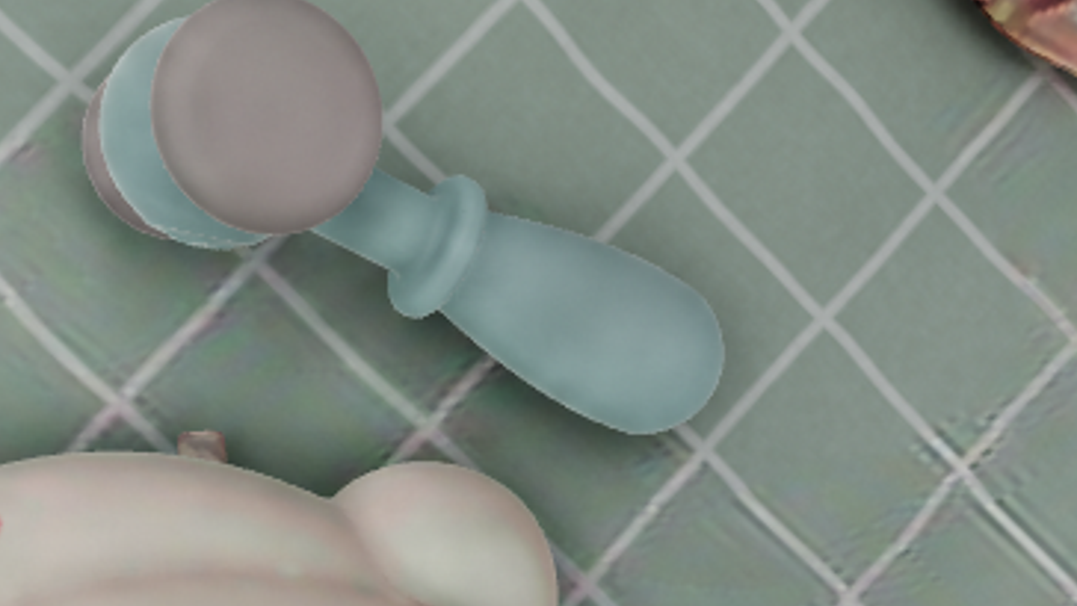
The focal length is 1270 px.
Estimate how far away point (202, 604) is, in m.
0.211
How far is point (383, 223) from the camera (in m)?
0.217
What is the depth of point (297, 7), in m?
0.177
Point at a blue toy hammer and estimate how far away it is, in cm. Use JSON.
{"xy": [232, 149], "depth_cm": 17.5}
